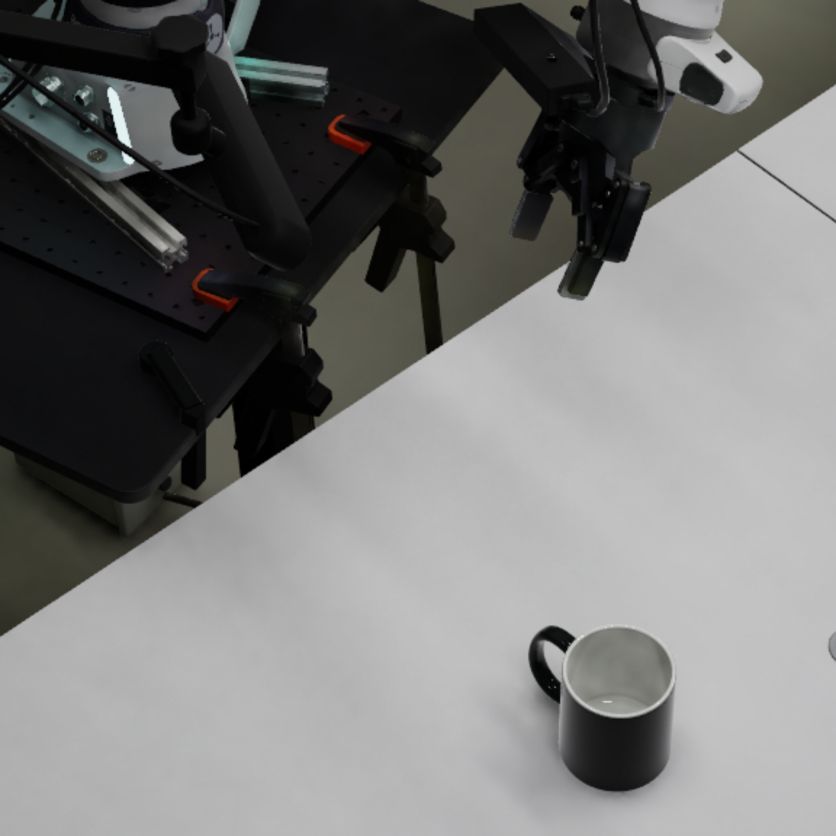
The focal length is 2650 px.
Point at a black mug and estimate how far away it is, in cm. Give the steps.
Pixel: (613, 690)
Endpoints: (602, 625), (602, 789)
Size in pixels = 789 − 625 = 164 px
Physical size ≈ 12.1 cm
Distance = focal length × physical size / size in pixels = 2650 × 12.1 / 164 = 195.5 cm
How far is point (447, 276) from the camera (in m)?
3.281
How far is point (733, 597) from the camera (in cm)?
203.8
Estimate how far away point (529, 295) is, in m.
2.253
